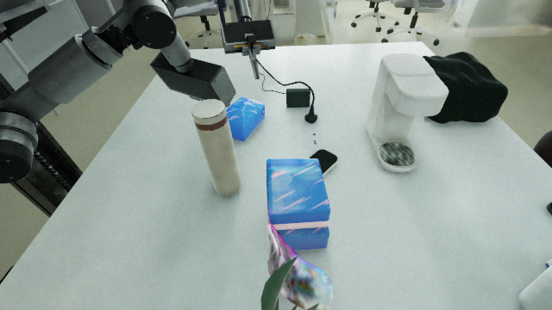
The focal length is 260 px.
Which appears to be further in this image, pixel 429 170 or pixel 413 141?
pixel 413 141

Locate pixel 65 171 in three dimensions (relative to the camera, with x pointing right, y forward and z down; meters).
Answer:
(-0.700, 0.863, 0.056)

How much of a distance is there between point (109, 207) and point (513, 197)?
89.3cm

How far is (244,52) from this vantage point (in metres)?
0.791

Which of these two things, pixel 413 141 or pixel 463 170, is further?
pixel 413 141

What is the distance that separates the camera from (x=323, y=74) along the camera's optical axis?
39.58 inches

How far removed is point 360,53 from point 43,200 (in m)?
1.261

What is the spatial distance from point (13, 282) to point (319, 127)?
74.5 cm

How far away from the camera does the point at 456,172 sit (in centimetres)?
61.8

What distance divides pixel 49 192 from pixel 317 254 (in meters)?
0.803

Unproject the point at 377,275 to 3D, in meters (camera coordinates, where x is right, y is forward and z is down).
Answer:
(0.178, 0.455, 0.213)

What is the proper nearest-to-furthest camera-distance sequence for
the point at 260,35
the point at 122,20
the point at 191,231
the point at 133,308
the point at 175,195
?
1. the point at 122,20
2. the point at 133,308
3. the point at 191,231
4. the point at 175,195
5. the point at 260,35

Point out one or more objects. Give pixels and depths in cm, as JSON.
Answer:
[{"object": "power adapter", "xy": [299, 98], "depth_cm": 82.0}, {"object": "cream cylinder", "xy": [215, 110], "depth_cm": 45.8}, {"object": "white tabletop appliance", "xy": [405, 76], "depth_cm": 54.9}, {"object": "cream water cup", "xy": [228, 164], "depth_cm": 53.2}]

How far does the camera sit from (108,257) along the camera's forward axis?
0.502m

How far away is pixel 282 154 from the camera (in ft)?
2.262

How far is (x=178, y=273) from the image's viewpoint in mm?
474

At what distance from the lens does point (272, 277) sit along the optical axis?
8.64 inches

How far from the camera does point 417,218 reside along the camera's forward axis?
0.534 m
